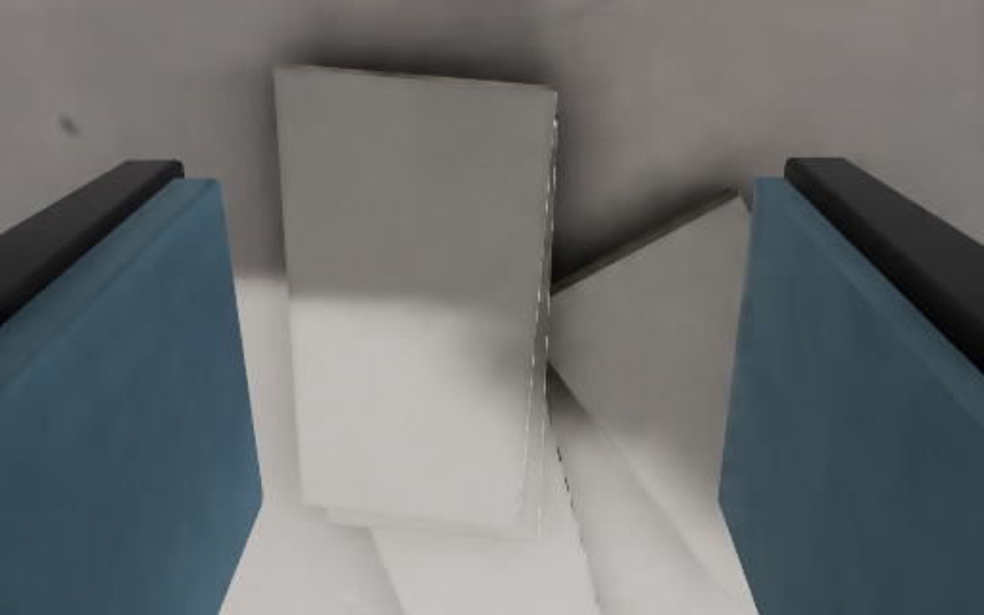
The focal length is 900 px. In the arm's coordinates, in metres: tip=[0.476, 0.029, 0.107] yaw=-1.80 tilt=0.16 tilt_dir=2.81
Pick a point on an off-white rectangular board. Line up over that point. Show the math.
Off-white rectangular board: pixel (408, 431)
Spot straight below the gripper: (498, 110)
Offset right in the image: about -0.014 m
Offset up in the image: about -0.050 m
Image right, in the arm's axes = (cos(yaw), sin(yaw)) = (cos(-1.80), sin(-1.80)) = (-0.227, -0.974)
Image up, in the arm's axes = (-sin(yaw), cos(yaw)) = (0.974, -0.227)
Move = offset right * image right + offset up * image up = -0.014 * (-0.227, -0.974) + (-0.050) * (0.974, -0.227) = (-0.046, 0.025) m
New position = tip + move = (0.476, 0.029) + (-0.046, 0.025) = (0.430, 0.054) m
Length of the move = sqrt((-0.046)^2 + 0.025^2) = 0.052 m
Lined up before the move (within 0.02 m)? 0.052 >= 0.02, so no
